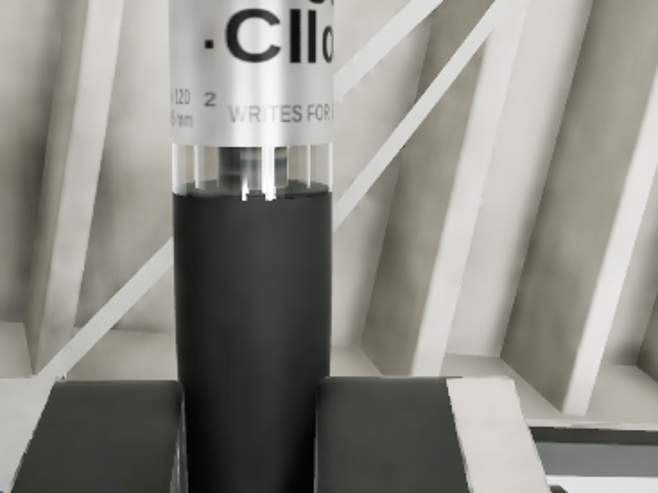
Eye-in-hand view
Of point (72, 208) and point (293, 479), is the latter farther from the camera?

no

Give me the direct distance from point (431, 49) to point (495, 153). In meters, please. Use a full sentence.

Taking depth into account, point (431, 49) and point (495, 153) are 0.023 metres apart.

What's the camera's distance to point (495, 153) (meters)? Tell me briefly.

Point (495, 153) appears at a camera distance of 0.176 metres.

What's the depth to point (447, 398) (meters)? Tell me briefly.

The depth at point (447, 398) is 0.073 metres.

Could you estimate how far point (431, 49) is from the camera (meters)? Use a full sentence.

From the viewpoint of this photo, point (431, 49) is 0.164 metres away.

